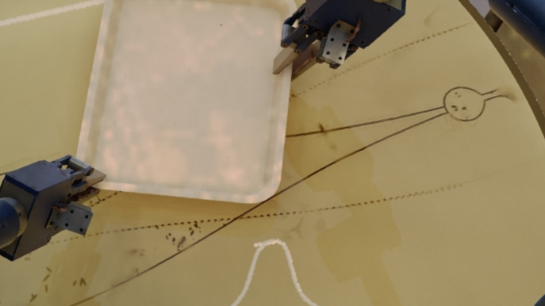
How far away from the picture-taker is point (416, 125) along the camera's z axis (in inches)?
74.20

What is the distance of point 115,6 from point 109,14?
0.020 m

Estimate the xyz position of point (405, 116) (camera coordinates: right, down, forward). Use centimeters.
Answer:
(15.7, -4.3, 189.0)

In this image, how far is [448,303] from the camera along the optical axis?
1764 millimetres

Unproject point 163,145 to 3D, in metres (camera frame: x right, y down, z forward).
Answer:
(-0.124, -0.009, 1.827)

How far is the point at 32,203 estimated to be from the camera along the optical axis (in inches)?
62.68

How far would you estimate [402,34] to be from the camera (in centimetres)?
195.4

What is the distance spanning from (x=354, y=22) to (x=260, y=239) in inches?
10.36

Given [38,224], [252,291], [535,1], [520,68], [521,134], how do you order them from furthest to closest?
[520,68] → [521,134] → [252,291] → [38,224] → [535,1]

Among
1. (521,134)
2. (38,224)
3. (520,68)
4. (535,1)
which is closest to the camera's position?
(535,1)

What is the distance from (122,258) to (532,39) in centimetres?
57.2

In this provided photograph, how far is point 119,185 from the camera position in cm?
177.6

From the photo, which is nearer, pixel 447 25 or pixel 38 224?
pixel 38 224

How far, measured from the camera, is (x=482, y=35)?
195.9cm

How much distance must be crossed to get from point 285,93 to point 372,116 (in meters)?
0.111

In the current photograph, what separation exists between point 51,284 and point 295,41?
0.386 metres

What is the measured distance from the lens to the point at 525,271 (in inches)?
70.45

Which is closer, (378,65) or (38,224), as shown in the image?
(38,224)

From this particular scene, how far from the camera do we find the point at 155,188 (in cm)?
177.6

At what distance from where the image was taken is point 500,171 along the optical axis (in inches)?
73.10

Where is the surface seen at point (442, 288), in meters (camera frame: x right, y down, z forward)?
(0.188, 0.150, 1.774)

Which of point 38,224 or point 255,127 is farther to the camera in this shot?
point 255,127

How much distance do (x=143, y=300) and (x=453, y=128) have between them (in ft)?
1.389
